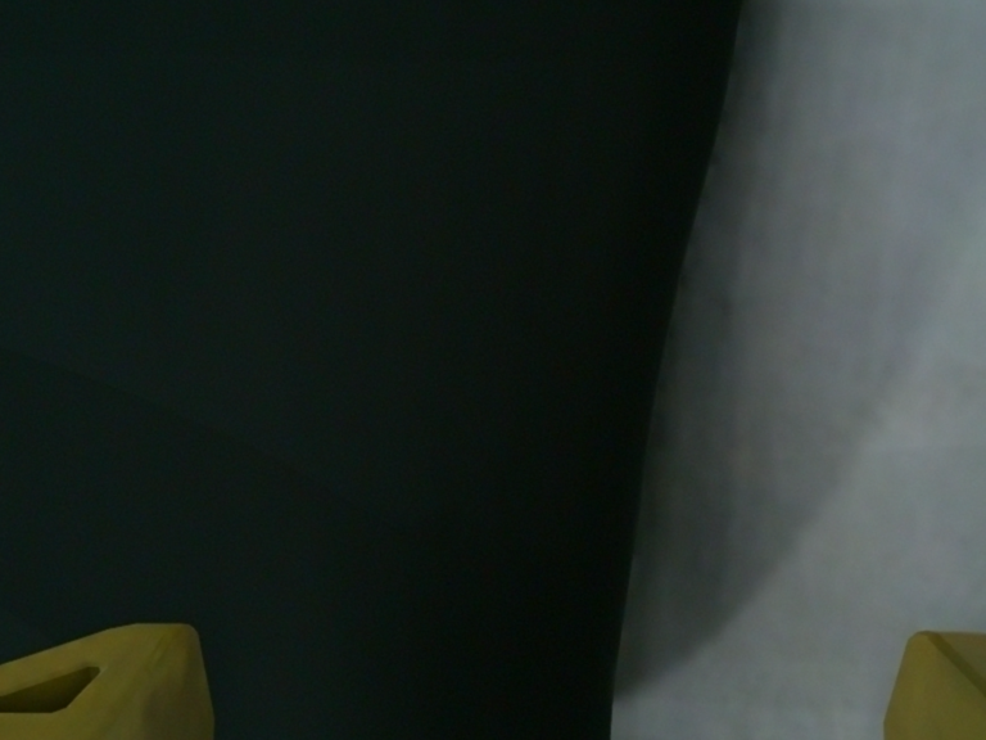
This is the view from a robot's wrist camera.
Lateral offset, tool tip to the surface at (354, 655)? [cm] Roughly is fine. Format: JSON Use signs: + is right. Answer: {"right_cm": -2}
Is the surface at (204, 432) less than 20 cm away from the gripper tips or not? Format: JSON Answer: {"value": true}
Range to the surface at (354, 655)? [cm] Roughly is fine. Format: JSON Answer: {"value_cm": 11}
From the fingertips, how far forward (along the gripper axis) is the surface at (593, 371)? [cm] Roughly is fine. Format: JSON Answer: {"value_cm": 2}
